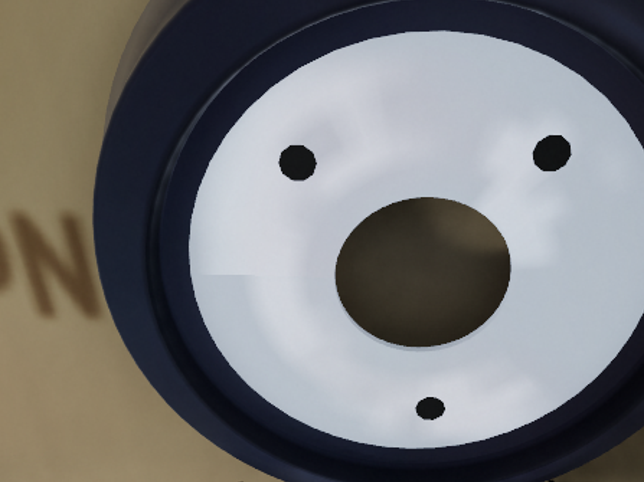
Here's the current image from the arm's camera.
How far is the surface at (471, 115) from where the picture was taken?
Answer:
Somewhere near 0.060 m.
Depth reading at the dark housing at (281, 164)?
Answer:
About 0.064 m from the camera.
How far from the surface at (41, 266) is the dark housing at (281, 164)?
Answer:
Roughly 0.062 m in a straight line.
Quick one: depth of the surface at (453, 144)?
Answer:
The depth is 0.061 m.
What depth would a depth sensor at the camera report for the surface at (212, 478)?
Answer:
It's about 0.125 m away.
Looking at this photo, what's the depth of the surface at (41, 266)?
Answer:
Its depth is about 0.104 m.
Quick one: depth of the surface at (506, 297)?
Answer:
Roughly 0.070 m from the viewpoint.
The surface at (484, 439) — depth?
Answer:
0.080 m from the camera.
